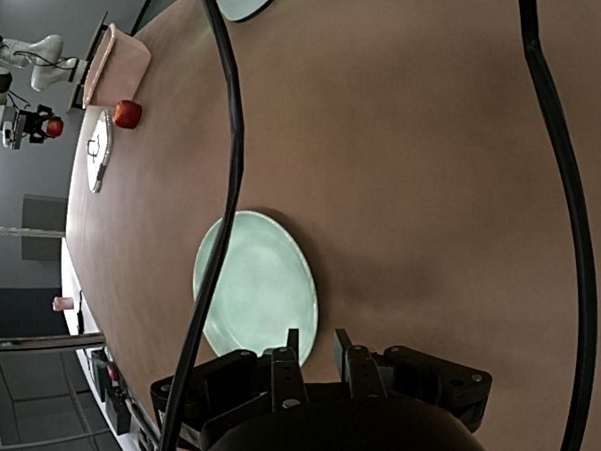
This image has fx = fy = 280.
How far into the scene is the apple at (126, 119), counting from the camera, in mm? 558 millimetres.
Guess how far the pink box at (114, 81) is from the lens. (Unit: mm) 572 millimetres.
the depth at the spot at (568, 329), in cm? 13.4 centimetres.
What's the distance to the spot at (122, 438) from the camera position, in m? 0.823 metres.
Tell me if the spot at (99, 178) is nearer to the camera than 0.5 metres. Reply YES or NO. NO.
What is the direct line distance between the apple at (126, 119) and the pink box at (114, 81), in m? 0.154 metres.
